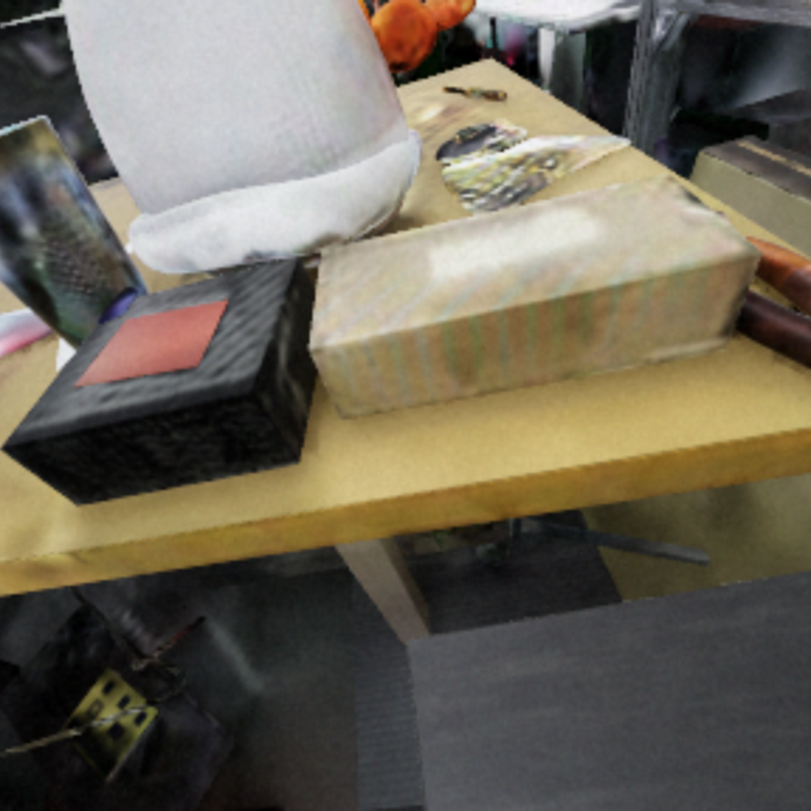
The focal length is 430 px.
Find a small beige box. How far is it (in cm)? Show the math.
Position in the image: (533, 280)
Endpoints: (310, 331), (762, 251)
Size in pixels = √((762 − 310)² + (331 − 251)²) = 459 px
True size ≈ 15.9 cm
Distance from the camera = focal length × true size / size in pixels = 430 × 15.9 / 459 = 14.9 cm
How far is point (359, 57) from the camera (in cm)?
22.3
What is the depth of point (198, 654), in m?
0.933
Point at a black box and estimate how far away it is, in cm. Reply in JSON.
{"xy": [204, 390], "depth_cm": 16.6}
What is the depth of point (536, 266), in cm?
16.8
